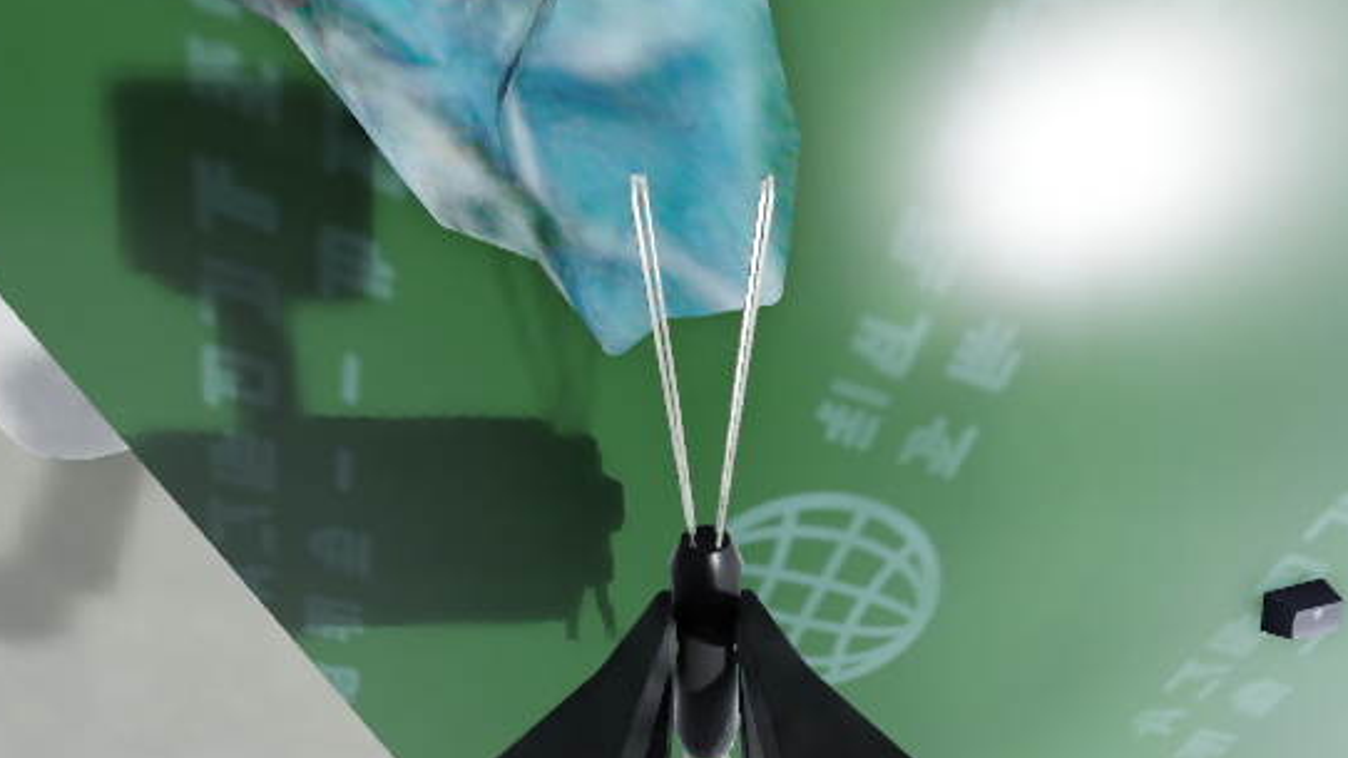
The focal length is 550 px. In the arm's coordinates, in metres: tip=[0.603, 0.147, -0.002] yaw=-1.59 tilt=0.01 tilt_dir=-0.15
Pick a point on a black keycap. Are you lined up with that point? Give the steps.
Black keycap: at (1284, 605)
Going straight down, the gripper lands at: (707, 488)
Offset right in the image ≈ 0.185 m
Offset up in the image ≈ -0.042 m
Image right, in the arm's axes = (cos(yaw), sin(yaw)) = (cos(-1.59), sin(-1.59)) = (-0.019, -1.000)
Image up, in the arm's axes = (-sin(yaw), cos(yaw)) = (1.000, -0.019)
Move = offset right × image right + offset up × image up = 0.185 × (-0.019, -1.000) + (-0.042) × (1.000, -0.019) = (-0.046, -0.184) m
New position = tip + move = (0.603, 0.147) + (-0.046, -0.184) = (0.557, -0.037) m
Distance to move = √((-0.046)² + (-0.184)²) = 0.190 m
Lined up (within 0.02 m)? 0.190 ≥ 0.02, so no
